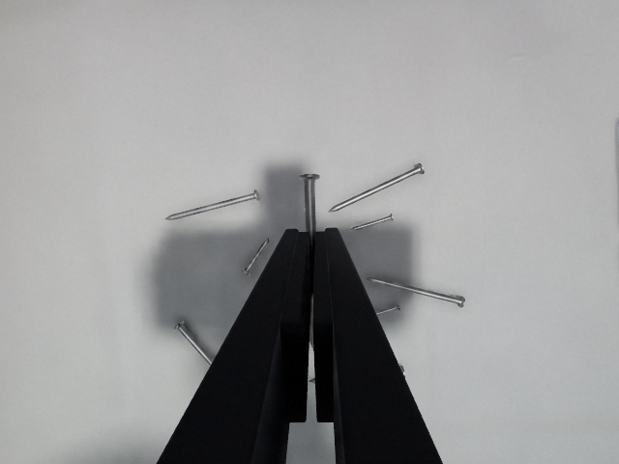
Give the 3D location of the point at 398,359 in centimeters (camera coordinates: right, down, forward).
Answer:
(5.6, 7.8, 14.8)

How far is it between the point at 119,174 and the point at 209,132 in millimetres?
60

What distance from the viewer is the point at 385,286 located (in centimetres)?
14.5

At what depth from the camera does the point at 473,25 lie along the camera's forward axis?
0.433 ft

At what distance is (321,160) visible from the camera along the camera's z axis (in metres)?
0.141

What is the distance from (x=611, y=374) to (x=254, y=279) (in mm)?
225

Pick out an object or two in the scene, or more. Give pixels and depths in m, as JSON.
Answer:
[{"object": "long grey nail", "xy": [198, 347], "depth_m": 0.149}]

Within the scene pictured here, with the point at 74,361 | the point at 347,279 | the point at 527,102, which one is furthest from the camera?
the point at 74,361

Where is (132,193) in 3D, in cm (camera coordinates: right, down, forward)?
(-10.5, -2.3, 14.8)

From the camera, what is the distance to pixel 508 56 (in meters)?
0.132

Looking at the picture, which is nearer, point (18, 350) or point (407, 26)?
point (407, 26)

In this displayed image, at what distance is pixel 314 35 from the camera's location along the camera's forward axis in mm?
136

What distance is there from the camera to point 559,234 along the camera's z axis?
0.454ft

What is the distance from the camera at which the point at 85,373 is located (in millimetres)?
158

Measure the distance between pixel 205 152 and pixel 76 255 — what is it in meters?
0.102

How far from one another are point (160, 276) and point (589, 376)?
10.60 inches

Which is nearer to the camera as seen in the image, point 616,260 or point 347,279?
point 347,279

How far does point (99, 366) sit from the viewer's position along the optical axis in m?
0.158
